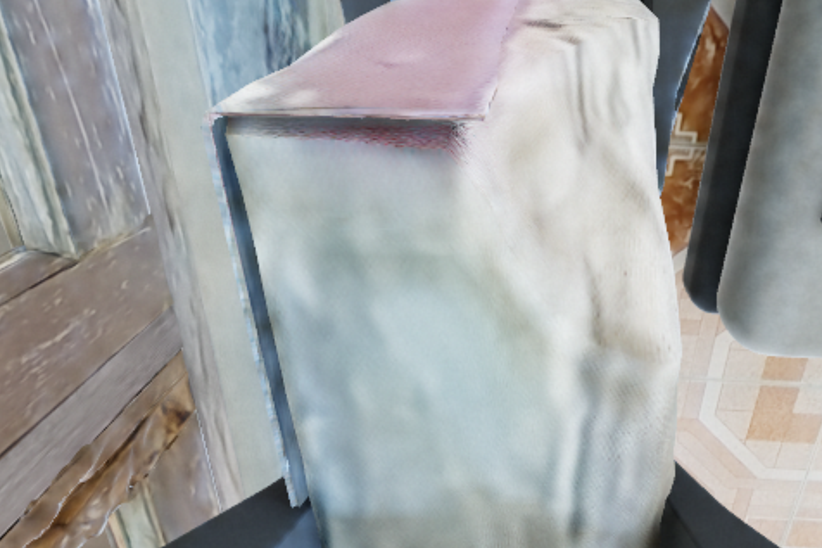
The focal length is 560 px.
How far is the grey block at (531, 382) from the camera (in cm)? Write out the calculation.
Real size ≈ 4.4 cm
Edges: (265, 402), (678, 372)
Size in the image = √((678 − 265)² + (402 − 372)²) = 414 px
Distance = focal length × real size ÷ size in the image = 560 × 4.4 ÷ 414 = 6.0 cm
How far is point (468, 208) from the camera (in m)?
0.048
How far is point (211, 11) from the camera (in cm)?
35.1
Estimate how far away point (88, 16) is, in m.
0.287
